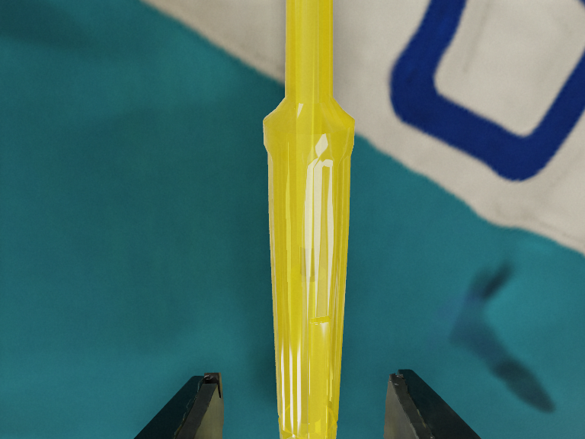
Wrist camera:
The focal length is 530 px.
- For a straight-on approach to the point at column 167, row 334, what lateral and vertical repositioning does the gripper need first? Use m. Just the number. Use signs: + is left and up.
= [0.027, 0.004]
- For a straight-on approach to the point at column 529, row 134, what lateral and vertical repositioning does the gripper need first? Use m. Just the number. Use signs: + is left and up.
= [-0.044, 0.041]
- For the point at column 533, row 390, what's the left/right correction for the gripper? Use m. Just the number. Use signs: + is left.
= -0.060
- How far is the point at column 529, row 134 from where the picture was taken? Use m. Just the number.
= 0.104
